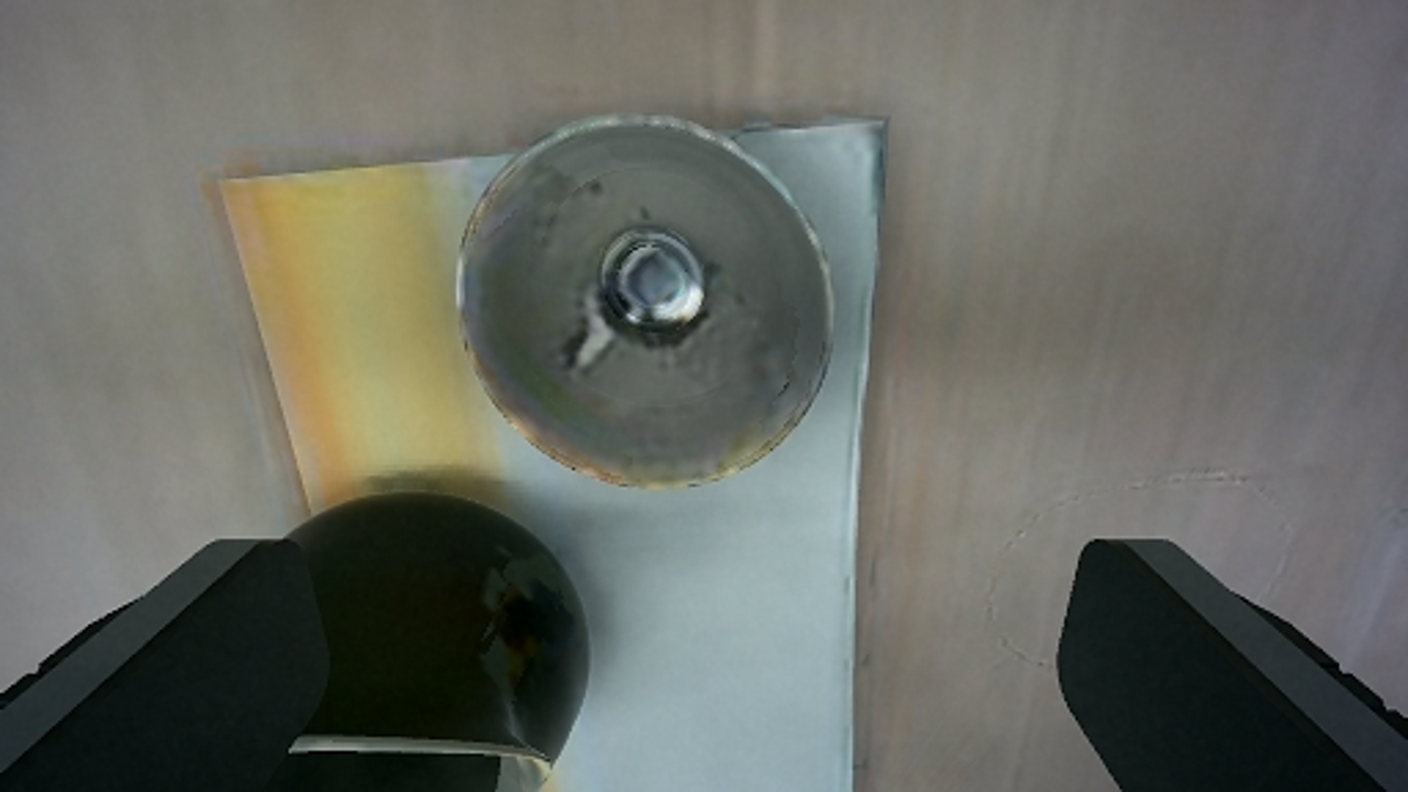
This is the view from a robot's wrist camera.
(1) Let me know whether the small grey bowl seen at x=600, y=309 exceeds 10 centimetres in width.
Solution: no
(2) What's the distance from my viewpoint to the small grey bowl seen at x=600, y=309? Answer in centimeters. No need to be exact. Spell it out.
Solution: fifteen centimetres
